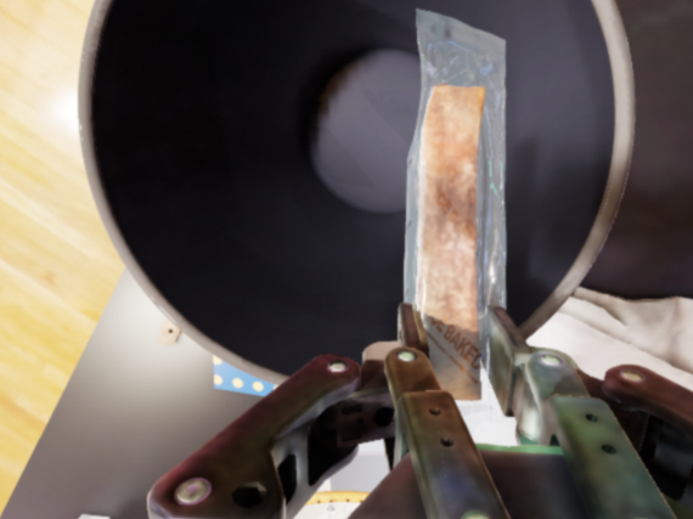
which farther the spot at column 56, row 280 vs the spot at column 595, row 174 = spot at column 56, row 280
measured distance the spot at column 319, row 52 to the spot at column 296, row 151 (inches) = 4
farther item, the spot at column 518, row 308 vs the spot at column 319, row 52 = spot at column 319, row 52
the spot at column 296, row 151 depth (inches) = 19
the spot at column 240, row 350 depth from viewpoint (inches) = 11
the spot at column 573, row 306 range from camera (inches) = 19
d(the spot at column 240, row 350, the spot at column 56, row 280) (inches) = 60
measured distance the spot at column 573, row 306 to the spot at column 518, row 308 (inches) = 11
